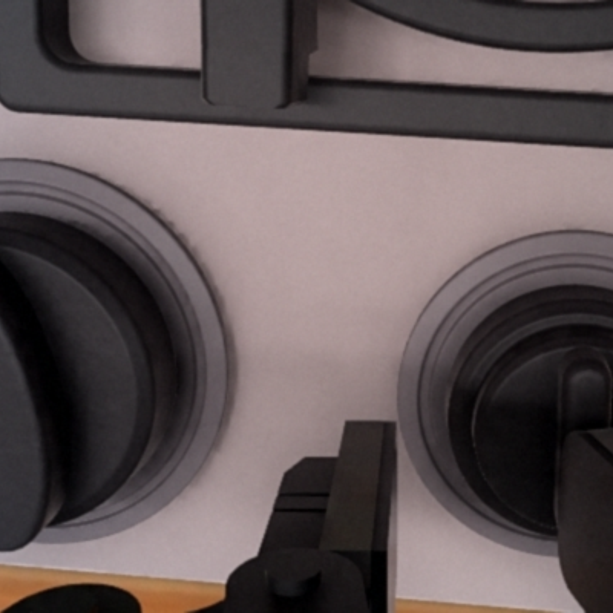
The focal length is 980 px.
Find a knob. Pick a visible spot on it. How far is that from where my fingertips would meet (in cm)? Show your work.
Where the fingertips would meet: at (490, 510), depth ~ 12.6 cm
Knob: at (69, 296), depth ~ 13.8 cm
Forward = object depth - fingertip depth = 13.8 - 12.6 = 1.2 cm
Right of the fingertips ~ -5.8 cm
Down from the fingertips ~ -2.7 cm
Distance = sqrt(forward**2 + right**2 + down**2) = sqrt(1.2**2 + (-5.8)**2 + (-2.7)**2) = 6.5 cm
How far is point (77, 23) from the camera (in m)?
0.143
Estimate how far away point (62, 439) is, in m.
0.141
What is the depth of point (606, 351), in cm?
13.3
